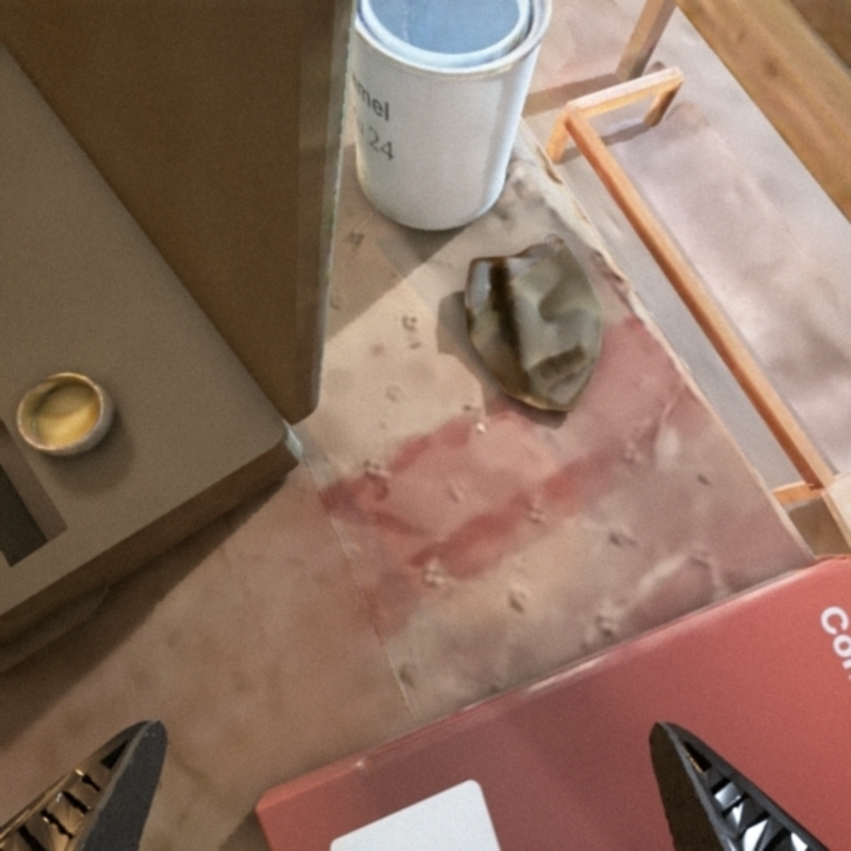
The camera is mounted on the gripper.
Determine the physical width of the round cap seen at (53, 414).
[A] 39 millimeters
[B] 150 millimeters
[C] 77 millimeters
Answer:
A
How far into the scene is the round cap seen at (53, 414), counting from the camera?
[A] 1007 millimeters
[B] 250 millimeters
[C] 2020 millimeters
[D] 502 millimeters
Answer:
B
